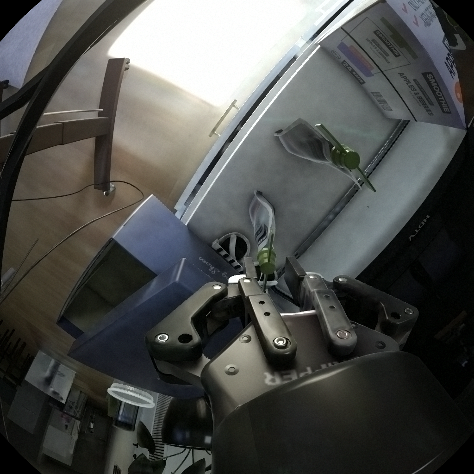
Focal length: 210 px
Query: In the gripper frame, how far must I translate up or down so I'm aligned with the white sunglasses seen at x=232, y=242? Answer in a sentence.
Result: The up/down move of the end effector in its own frame that lines it up with the white sunglasses seen at x=232, y=242 is 16 mm down.
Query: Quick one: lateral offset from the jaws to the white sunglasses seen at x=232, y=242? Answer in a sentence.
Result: Compared with the fingertips, the white sunglasses seen at x=232, y=242 sit off to the side by 30 mm left.
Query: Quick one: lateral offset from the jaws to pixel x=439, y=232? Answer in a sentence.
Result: Compared with the fingertips, pixel x=439, y=232 sits off to the side by 252 mm right.
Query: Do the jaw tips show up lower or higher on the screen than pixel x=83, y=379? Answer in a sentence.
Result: In the photo, the jaw tips appear higher than pixel x=83, y=379.
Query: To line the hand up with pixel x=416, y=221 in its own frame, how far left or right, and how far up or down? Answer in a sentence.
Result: In the tool frame, pointing the fingers straight at pixel x=416, y=221 calls for a shift of 244 mm right and 28 mm up.
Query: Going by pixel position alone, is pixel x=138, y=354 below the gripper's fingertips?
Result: Yes.
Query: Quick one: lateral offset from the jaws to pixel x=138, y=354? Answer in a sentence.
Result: Compared with the fingertips, pixel x=138, y=354 sits off to the side by 153 mm left.
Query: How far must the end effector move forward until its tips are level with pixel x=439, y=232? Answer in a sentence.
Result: Along the tool axis, pixel x=439, y=232 sits beyond the tool tip by 27 mm.
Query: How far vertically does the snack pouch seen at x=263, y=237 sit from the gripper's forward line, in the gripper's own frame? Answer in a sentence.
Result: The vertical component of the snack pouch seen at x=263, y=237's offset from the gripper axis, in the wrist image, is 16 mm up.
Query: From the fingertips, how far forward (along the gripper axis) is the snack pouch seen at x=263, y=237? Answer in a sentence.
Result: Moving straight along its axis, the tool tip reaches the level of the snack pouch seen at x=263, y=237 after 35 mm.
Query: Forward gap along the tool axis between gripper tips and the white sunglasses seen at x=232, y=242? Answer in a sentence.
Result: In the pointing direction, the distance still to close between the jaws and the white sunglasses seen at x=232, y=242 is 118 mm.
